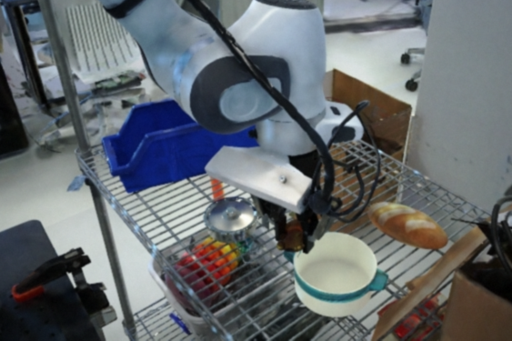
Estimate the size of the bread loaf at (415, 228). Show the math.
Actual size ≈ 14.1 cm
Opposite edges: (368, 210), (447, 241)
Size in the image = sqrt((447 - 368)^2 + (241 - 210)^2) = 85 px
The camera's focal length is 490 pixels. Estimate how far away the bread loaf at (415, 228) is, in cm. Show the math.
Depth = focal length * actual size / size in the image = 490 * 14.1 / 85 = 81.3 cm
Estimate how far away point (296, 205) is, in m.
0.522
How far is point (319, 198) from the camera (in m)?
0.511
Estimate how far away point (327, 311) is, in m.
0.711
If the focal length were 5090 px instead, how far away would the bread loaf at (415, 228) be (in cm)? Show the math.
Depth = focal length * actual size / size in the image = 5090 * 14.1 / 85 = 844.3 cm
